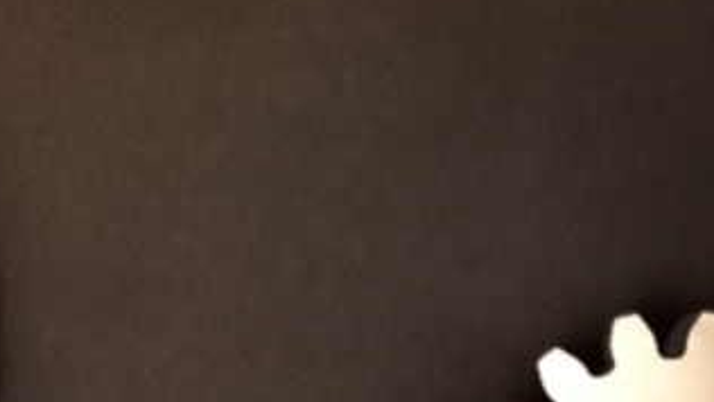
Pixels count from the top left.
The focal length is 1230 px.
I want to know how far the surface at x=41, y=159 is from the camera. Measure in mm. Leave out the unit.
156

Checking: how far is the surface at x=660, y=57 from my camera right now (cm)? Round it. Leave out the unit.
15

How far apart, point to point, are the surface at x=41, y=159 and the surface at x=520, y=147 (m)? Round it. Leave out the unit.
0.06

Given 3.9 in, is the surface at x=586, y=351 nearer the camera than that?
Nope

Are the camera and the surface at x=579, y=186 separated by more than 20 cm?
Nope

